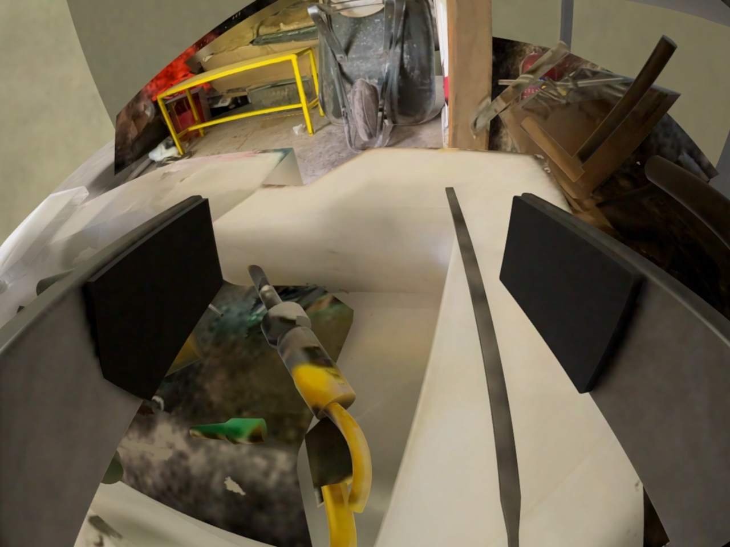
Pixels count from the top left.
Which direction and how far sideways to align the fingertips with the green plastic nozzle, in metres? Relative to the jaws, the side-to-side position of the green plastic nozzle is 0.085 meters left.
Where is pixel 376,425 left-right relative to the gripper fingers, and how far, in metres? Seen from the wrist camera, pixel 376,425 is offset from the fingertips by 0.009 meters right.
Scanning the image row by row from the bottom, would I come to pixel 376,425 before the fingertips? Yes.
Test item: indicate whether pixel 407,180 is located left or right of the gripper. Relative to my fingers, pixel 407,180 is on my right.
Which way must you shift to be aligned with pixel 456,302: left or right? To grasp pixel 456,302, the jaws have to slide right.
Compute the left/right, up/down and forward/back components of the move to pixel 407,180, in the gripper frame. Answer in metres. Measured from the fingertips in the gripper's frame, pixel 407,180 lies 0.038 meters right, 0.015 meters down and 0.162 meters forward.
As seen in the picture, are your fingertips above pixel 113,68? No.
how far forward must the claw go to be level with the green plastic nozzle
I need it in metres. Along where the gripper points, the separation between its tips and the green plastic nozzle is 0.024 meters.
